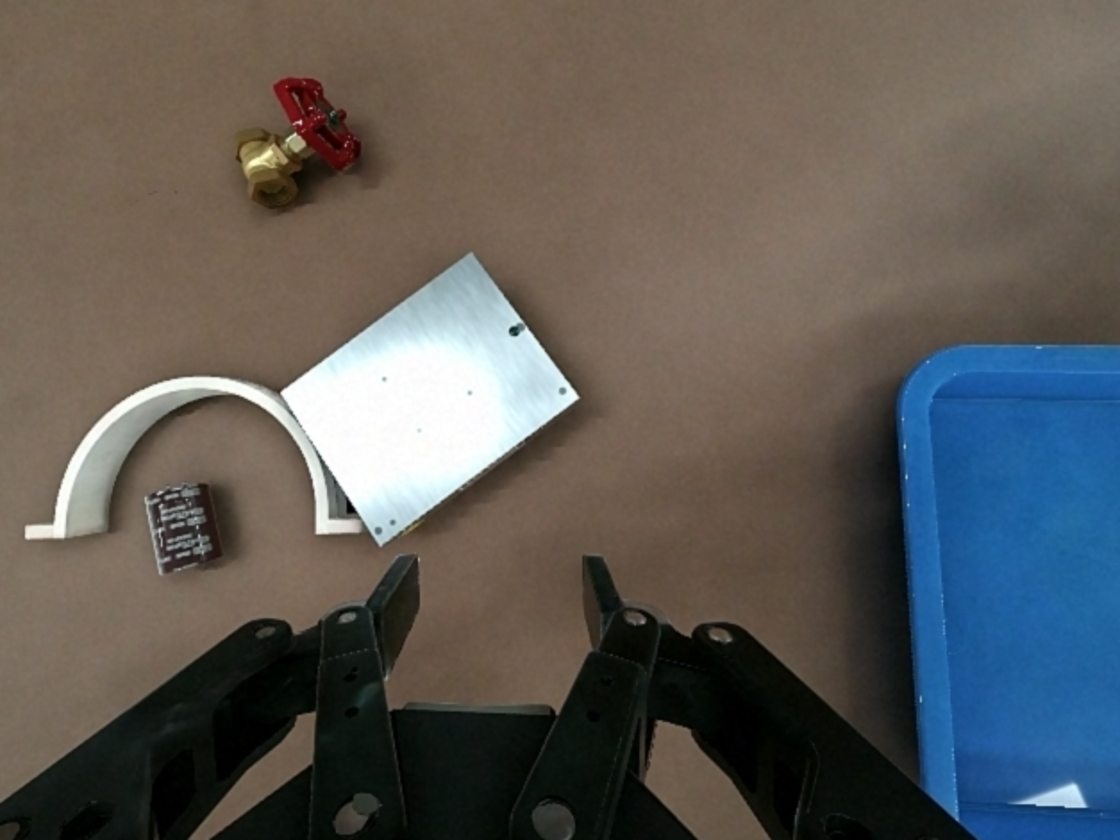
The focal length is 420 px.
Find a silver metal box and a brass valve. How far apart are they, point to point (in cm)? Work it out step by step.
Silver metal box: pixel (363, 406), depth ~ 22.3 cm
Brass valve: pixel (275, 192), depth ~ 27.4 cm
Difference in the image plane ~ 16.0 cm
Depth difference = 27.4 - 22.3 = 5.1 cm
Total distance = sqrt(difference in the image plane**2 + depth difference**2) = sqrt(16.0**2 + 5.1**2) = 16.8 cm
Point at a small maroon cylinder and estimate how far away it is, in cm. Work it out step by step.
Location: (197, 524)
Edge pixels: (176, 487), (191, 566)
Size in pixels = sqrt((191 - 176)**2 + (566 - 487)**2) = 80 px
True size ~ 4.5 cm
Depth = focal length * true size / size in pixels = 420 * 4.5 / 80 = 23.6 cm
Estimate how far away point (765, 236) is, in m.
0.260
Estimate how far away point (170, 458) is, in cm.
26.7
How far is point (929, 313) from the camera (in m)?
0.251
